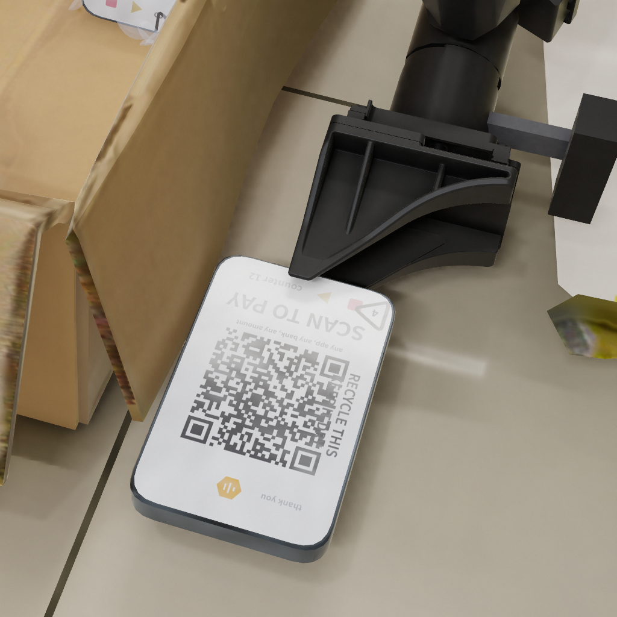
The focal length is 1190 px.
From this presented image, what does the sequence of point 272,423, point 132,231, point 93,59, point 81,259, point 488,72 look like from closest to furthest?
point 81,259 → point 132,231 → point 272,423 → point 488,72 → point 93,59

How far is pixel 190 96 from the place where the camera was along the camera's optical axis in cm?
55.0

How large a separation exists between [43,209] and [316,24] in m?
0.330

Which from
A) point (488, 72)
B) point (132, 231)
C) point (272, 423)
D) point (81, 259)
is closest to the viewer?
point (81, 259)

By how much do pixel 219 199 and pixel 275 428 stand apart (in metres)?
0.132

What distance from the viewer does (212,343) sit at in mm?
590

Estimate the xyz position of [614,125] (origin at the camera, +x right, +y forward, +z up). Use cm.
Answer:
(15.8, 61.2, 9.5)

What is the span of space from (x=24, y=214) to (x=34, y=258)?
0.018 m

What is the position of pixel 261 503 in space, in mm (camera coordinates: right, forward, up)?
(-22, 543, -89)

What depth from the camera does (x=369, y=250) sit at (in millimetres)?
667

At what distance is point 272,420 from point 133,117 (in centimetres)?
16.0

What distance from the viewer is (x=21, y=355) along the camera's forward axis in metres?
0.501

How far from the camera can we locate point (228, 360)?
58.5 cm

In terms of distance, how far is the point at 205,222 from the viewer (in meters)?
0.607

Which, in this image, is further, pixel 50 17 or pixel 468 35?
pixel 50 17

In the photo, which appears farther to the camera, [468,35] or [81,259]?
[468,35]

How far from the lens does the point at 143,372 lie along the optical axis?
22.35 inches

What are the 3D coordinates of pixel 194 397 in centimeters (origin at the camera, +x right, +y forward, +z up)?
(-5.5, 57.2, -4.3)

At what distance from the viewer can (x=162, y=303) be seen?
22.48 inches

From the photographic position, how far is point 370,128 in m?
0.611

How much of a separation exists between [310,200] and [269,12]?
12.2 cm

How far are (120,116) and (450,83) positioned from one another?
0.710ft

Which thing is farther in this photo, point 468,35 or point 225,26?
point 468,35
